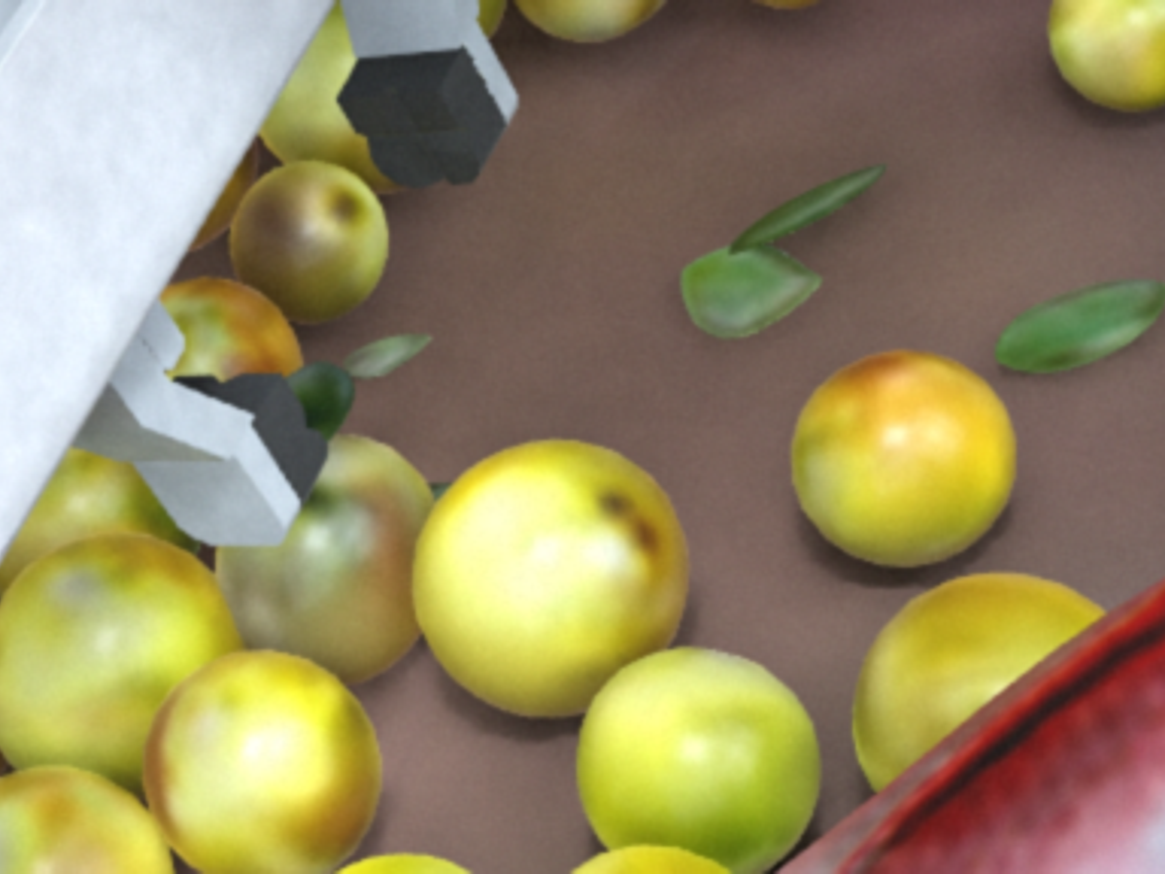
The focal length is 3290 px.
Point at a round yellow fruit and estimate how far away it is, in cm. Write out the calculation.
Position in the image: (568, 562)
Edges: (439, 661), (658, 485)
Size in pixels = sqrt((658 - 439)^2 + (661 - 485)^2) = 281 px
Actual size: about 4.1 cm
Depth = focal length * actual size / size in pixels = 3290 * 4.1 / 281 = 48.0 cm
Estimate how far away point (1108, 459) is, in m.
0.493
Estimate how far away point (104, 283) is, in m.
0.380
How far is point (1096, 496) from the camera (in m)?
0.488
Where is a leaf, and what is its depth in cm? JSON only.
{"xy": [1108, 311], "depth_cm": 51.2}
